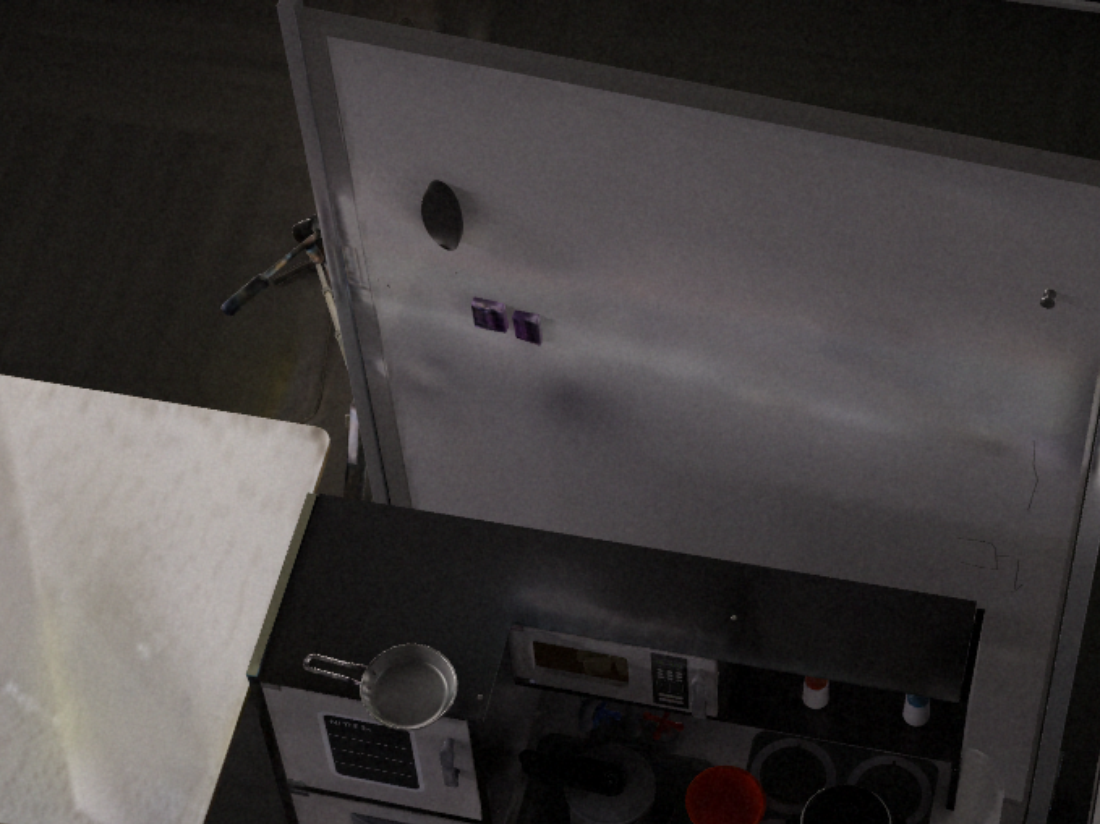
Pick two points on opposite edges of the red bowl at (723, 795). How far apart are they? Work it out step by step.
Actual span ≈ 10.9 cm
Opposite edges: (685, 802), (766, 802)
Span in pixels = 766 − 685 = 81 px
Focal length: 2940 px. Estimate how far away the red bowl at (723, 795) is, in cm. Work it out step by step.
Distance = focal length × actual span ÷ span in pixels = 2940 × 10.9 ÷ 81 = 395.6 cm
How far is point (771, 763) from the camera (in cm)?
406.6
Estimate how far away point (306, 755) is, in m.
3.916
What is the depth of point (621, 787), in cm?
401.4
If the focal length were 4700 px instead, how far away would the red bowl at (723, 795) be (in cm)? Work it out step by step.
Distance = focal length × actual span ÷ span in pixels = 4700 × 10.9 ÷ 81 = 632.5 cm
